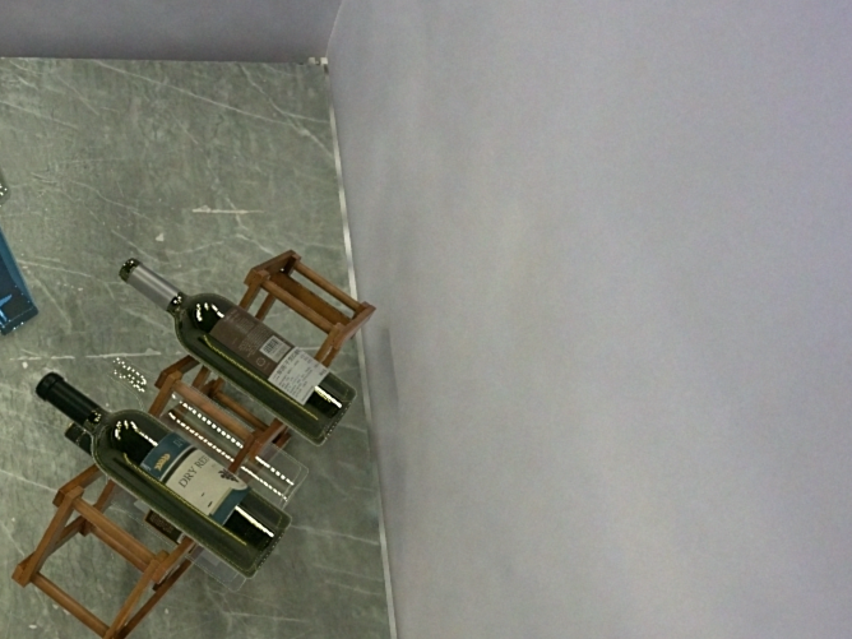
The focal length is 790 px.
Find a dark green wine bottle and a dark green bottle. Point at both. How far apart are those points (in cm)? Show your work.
Dark green wine bottle: at (218, 327), depth ≈ 83.0 cm
Dark green bottle: at (208, 503), depth ≈ 76.0 cm
Gap across the image ≈ 17.0 cm
Depth gap = 83.0 - 76.0 = 7.0 cm
Straight-line distance = √(gap across the image² + depth gap²) = √(17.0² + 7.0²) = 18.4 cm
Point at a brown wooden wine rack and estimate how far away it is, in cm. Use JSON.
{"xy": [123, 541], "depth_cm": 75.9}
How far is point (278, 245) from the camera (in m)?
1.170
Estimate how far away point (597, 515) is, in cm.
48.4
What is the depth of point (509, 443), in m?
0.618
